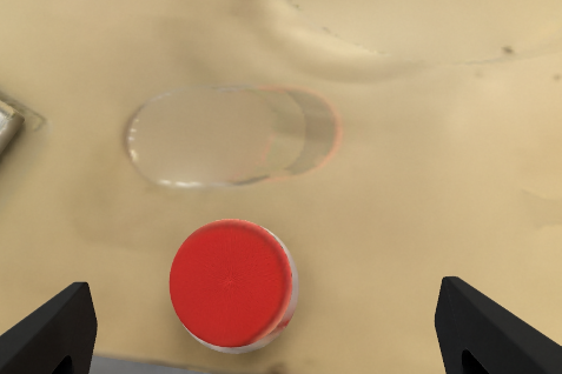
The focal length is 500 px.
Q1. you're the gripper. is the spot at pixel column 238, row 271 less than 0.099 metres from your fingertips?
A: No
B: Yes
A1. B

Q2. Estimate the sideways and vertical offset of the spot at pixel column 260, row 327 from the gripper's line of sight.
A: 0.00 metres to the left, then 0.04 metres up
B: 0.00 metres to the left, then 0.04 metres down
A2. B

Q3. Robot, how far forward along the gripper's pointing direction is the spot at pixel column 251, row 327 from your fingertips?
A: 0.09 metres
B: 0.03 metres
C: 0.01 metres
D: 0.05 metres
A3. B

Q4. Please report the up or down distance, in the wrist camera image, between the gripper's pointing line and the spot at pixel column 251, row 327.
A: 0.04 metres up
B: 0.04 metres down
A4. B

